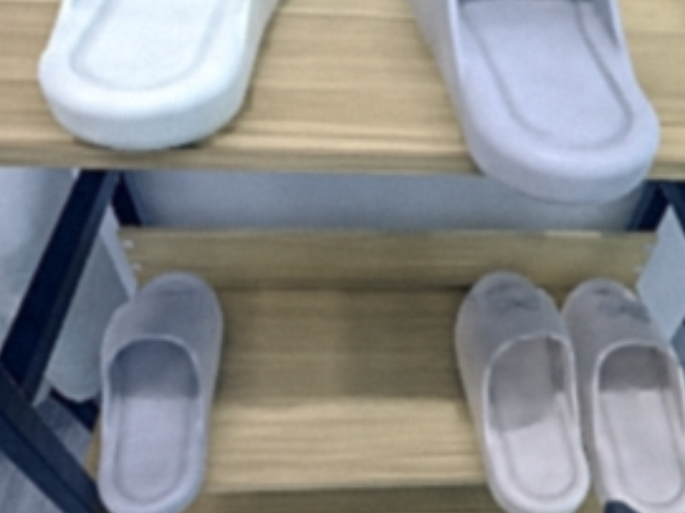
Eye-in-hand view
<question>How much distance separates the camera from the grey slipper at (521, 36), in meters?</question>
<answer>0.325</answer>
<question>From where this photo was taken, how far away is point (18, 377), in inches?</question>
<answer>17.9</answer>
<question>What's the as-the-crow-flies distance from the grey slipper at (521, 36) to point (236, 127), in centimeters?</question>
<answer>15.4</answer>
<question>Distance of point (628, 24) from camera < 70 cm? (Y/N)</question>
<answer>Y</answer>
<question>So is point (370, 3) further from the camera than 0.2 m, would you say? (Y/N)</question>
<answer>Y</answer>
